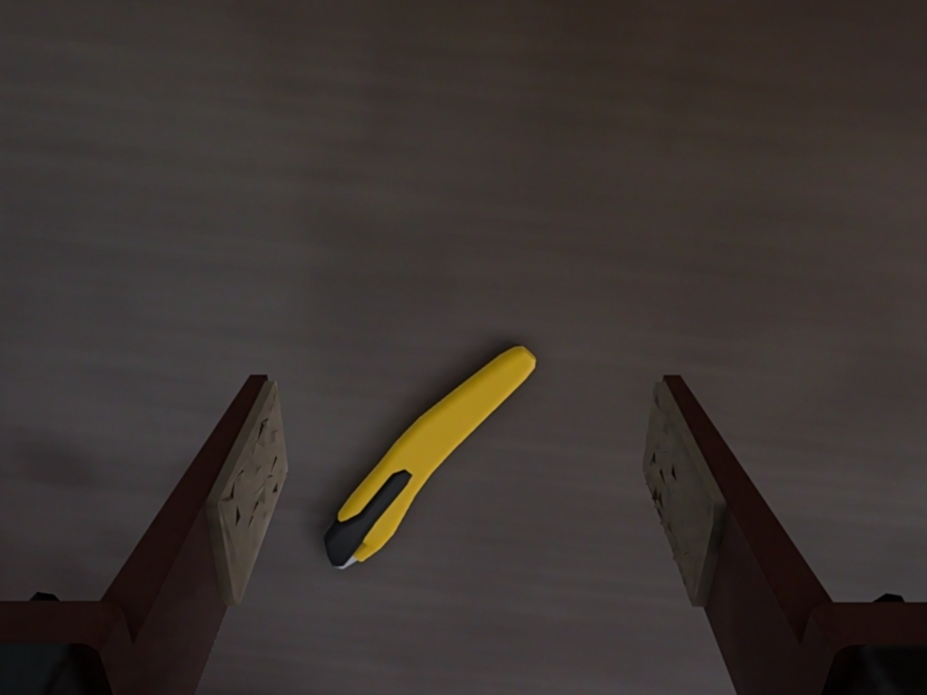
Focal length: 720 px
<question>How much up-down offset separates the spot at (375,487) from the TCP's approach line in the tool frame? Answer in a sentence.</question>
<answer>The spot at (375,487) is 0.069 metres down.</answer>
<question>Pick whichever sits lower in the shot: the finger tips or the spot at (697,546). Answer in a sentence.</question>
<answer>In the shot, the spot at (697,546) appears lower than the finger tips.</answer>
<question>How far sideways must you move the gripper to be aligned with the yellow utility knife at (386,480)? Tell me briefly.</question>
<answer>For the yellow utility knife: 0.026 metres left.</answer>
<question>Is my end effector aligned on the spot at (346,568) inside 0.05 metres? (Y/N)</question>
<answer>N</answer>
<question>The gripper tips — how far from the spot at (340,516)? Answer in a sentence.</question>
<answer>Distance is 0.114 metres.</answer>
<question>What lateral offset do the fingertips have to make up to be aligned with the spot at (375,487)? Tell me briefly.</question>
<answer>Around 0.030 metres left.</answer>
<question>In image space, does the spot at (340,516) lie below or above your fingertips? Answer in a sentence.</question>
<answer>In the picture, the spot at (340,516) is below the fingertips.</answer>
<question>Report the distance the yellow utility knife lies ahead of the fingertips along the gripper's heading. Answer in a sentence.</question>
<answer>It's 0.068 metres.</answer>
